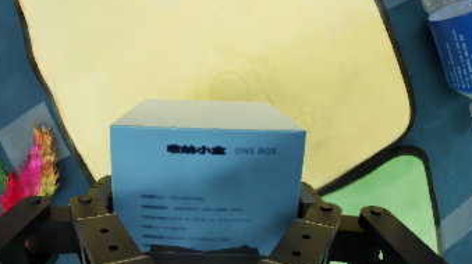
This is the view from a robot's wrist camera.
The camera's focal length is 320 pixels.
Prompt: wrist view, how much up or down to line the jaws with the colourful feather shuttlecock at pixel 31,179 (cm)? Return JSON. Count down as positive.
Response: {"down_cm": 4.1}

Prompt: With 20 cm more along my pointing direction, would I still be short of the colourful feather shuttlecock at pixel 31,179? Return JSON.
Response: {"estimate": false}

Prompt: Measure the sideways offset of the colourful feather shuttlecock at pixel 31,179 from the jaws. (Unit: cm) Return JSON. Use signs: + is right.
Response: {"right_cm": -15.3}

